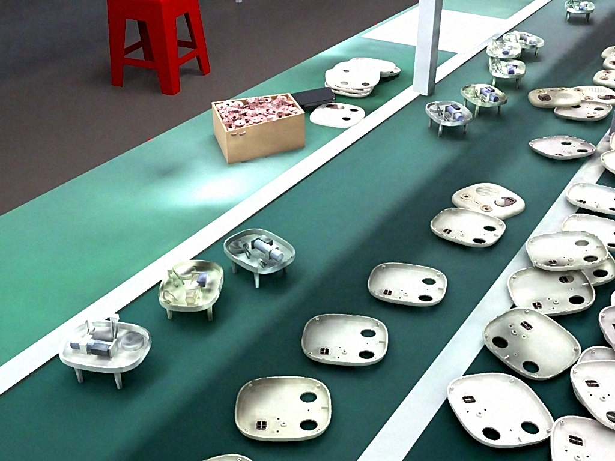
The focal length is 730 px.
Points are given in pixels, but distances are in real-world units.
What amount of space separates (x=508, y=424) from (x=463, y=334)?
16.1 cm

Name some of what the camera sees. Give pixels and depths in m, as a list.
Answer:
- box (254,134): 1.327 m

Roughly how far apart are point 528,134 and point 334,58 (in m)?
0.582

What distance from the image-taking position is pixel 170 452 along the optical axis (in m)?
0.776

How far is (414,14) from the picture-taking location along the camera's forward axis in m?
2.146

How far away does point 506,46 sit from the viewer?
1.761m

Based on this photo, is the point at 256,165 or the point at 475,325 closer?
the point at 475,325

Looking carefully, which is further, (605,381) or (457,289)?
(457,289)

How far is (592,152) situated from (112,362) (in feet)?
3.108

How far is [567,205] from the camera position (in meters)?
1.202

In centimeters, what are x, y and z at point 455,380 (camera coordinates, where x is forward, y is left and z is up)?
(83.1, -17.0, -17.2)

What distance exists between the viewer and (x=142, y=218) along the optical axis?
3.851 ft

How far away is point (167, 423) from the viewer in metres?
0.811

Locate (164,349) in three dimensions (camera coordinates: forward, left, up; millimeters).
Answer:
(915, 180, -150)

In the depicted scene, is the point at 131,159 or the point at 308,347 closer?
the point at 308,347

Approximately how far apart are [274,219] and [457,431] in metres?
0.504

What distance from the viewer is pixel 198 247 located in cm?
110.1

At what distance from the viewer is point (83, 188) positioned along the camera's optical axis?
4.132 ft
